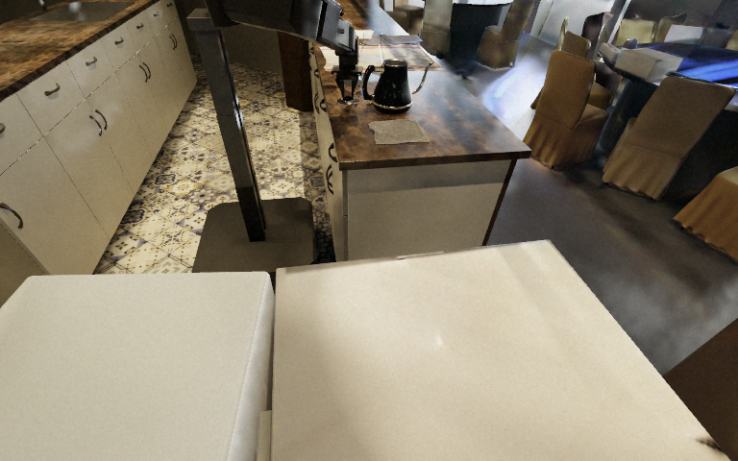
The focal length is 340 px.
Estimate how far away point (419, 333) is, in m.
0.788
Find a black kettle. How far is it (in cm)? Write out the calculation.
Pixel: (395, 73)
Opposite edges: (392, 115), (398, 59)
Apparent size = √((398 − 392)² + (115 − 59)²) = 56 px
Actual size ≈ 20.5 cm
Depth = focal length × actual size ÷ apparent size = 340 × 20.5 ÷ 56 = 124.5 cm
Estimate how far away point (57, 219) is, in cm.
160.8
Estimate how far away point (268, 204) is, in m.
2.091
